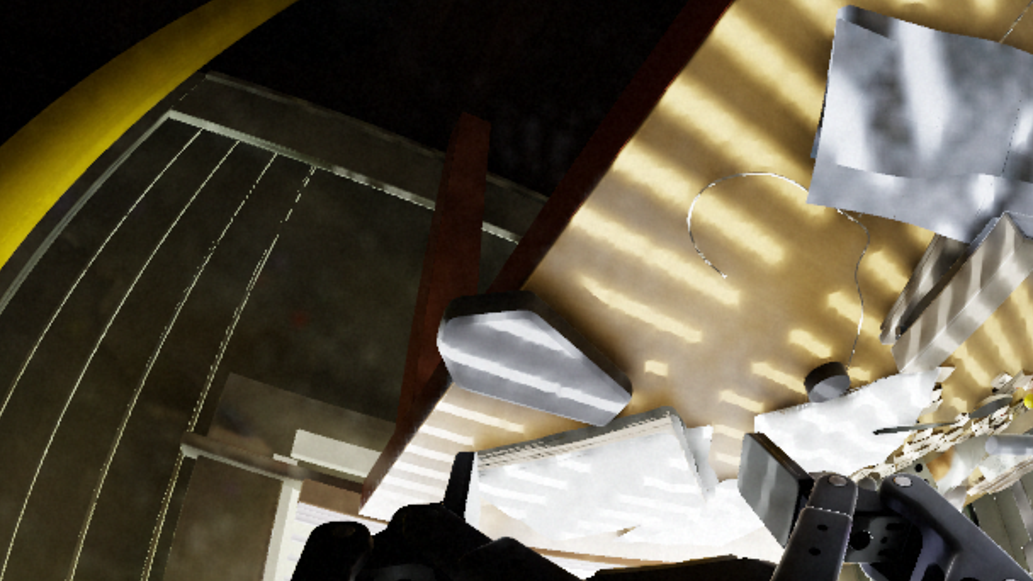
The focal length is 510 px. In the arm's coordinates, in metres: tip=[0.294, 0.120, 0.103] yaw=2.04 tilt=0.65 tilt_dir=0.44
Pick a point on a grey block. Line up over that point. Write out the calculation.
Grey block: at (559, 366)
Where the gripper would land: (583, 268)
Offset right in the picture ≈ -0.010 m
Offset up in the picture ≈ -0.050 m
Picture right, in the arm's axes = (cos(yaw), sin(yaw)) = (cos(2.04), sin(2.04)) = (-0.452, 0.892)
Picture up, in the arm's axes = (-sin(yaw), cos(yaw)) = (-0.892, -0.452)
Move = offset right × picture right + offset up × picture up = -0.010 × (-0.452, 0.892) + (-0.050) × (-0.892, -0.452) = (0.049, 0.014) m
Goal = tip + move = (0.294, 0.120) + (0.049, 0.014) = (0.343, 0.134) m
Distance to move = √(0.049² + 0.014²) = 0.051 m
Lined up before the move (within 0.02 m)? 0.051 ≥ 0.02, so no
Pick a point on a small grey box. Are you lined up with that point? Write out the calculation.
Small grey box: at (921, 330)
Where the gripper would land: (583, 268)
Offset right in the picture ≈ 0.186 m
Offset up in the picture ≈ -0.015 m
Picture right, in the arm's axes = (cos(yaw), sin(yaw)) = (cos(2.04), sin(2.04)) = (-0.452, 0.892)
Picture up, in the arm's axes = (-sin(yaw), cos(yaw)) = (-0.892, -0.452)
Move = offset right × picture right + offset up × picture up = 0.186 × (-0.452, 0.892) + (-0.015) × (-0.892, -0.452) = (-0.071, 0.173) m
Goal = tip + move = (0.294, 0.120) + (-0.071, 0.173) = (0.223, 0.293) m
Distance to move = √((-0.071)² + 0.173²) = 0.187 m
Lined up (within 0.02 m)? 0.187 ≥ 0.02, so no
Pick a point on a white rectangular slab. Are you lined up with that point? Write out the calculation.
White rectangular slab: at (643, 449)
Where the gripper would land: (583, 268)
Offset right in the picture ≈ 0.048 m
Offset up in the picture ≈ -0.138 m
Picture right, in the arm's axes = (cos(yaw), sin(yaw)) = (cos(2.04), sin(2.04)) = (-0.452, 0.892)
Picture up, in the arm's axes = (-sin(yaw), cos(yaw)) = (-0.892, -0.452)
Move = offset right × picture right + offset up × picture up = 0.048 × (-0.452, 0.892) + (-0.138) × (-0.892, -0.452) = (0.101, 0.105) m
Goal = tip + move = (0.294, 0.120) + (0.101, 0.105) = (0.395, 0.225) m
Distance to move = √(0.101² + 0.105²) = 0.146 m
Lined up (within 0.02 m)? 0.146 ≥ 0.02, so no
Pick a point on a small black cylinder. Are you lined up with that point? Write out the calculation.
Small black cylinder: at (819, 389)
Where the gripper would land: (583, 268)
Offset right in the picture ≈ 0.160 m
Offset up in the picture ≈ -0.091 m
Picture right, in the arm's axes = (cos(yaw), sin(yaw)) = (cos(2.04), sin(2.04)) = (-0.452, 0.892)
Picture up, in the arm's axes = (-sin(yaw), cos(yaw)) = (-0.892, -0.452)
Move = offset right × picture right + offset up × picture up = 0.160 × (-0.452, 0.892) + (-0.091) × (-0.892, -0.452) = (0.009, 0.184) m
Goal = tip + move = (0.294, 0.120) + (0.009, 0.184) = (0.303, 0.304) m
Distance to move = √(0.009² + 0.184²) = 0.184 m
Lined up (within 0.02 m)? 0.184 ≥ 0.02, so no
